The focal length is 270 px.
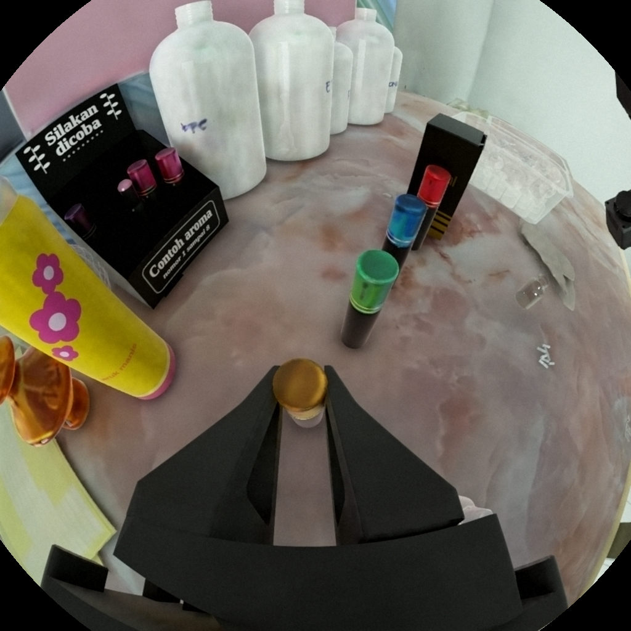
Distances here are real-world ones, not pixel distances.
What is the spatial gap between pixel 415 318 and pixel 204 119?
0.237m

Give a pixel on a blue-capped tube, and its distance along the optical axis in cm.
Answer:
(410, 204), 13.3 cm

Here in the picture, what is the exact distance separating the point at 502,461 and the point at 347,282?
7.13 inches

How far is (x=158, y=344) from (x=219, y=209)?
0.430 feet

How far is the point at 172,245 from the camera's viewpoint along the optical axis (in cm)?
18.1

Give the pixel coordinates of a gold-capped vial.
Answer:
(301, 403)

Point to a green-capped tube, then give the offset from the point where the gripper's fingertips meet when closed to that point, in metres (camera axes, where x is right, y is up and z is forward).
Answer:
(365, 301), offset (0.029, 0.032, 0.012)

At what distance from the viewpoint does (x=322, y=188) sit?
26.1 cm

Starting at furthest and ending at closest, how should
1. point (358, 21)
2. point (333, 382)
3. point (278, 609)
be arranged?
point (358, 21) → point (333, 382) → point (278, 609)

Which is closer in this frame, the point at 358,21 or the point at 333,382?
the point at 333,382

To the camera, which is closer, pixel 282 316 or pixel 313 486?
pixel 313 486

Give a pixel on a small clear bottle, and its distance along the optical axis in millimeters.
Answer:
(526, 296), 184 millimeters

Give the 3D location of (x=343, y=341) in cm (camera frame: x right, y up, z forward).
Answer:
(1.9, -1.7, 17.5)

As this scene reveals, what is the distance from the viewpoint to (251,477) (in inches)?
3.23

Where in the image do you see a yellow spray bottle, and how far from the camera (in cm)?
(66, 331), 7.5 cm

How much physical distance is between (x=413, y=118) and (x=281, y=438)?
56.1 centimetres

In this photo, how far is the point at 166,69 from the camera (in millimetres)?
119

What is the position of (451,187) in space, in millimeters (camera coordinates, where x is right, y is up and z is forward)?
(111, 104, 180)

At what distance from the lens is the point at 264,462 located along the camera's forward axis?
0.281 feet

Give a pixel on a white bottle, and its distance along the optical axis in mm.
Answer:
(215,111), 165 mm

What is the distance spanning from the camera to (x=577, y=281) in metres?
0.217

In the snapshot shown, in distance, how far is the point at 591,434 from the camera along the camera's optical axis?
134 mm

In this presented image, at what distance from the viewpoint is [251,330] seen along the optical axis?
18.3 centimetres
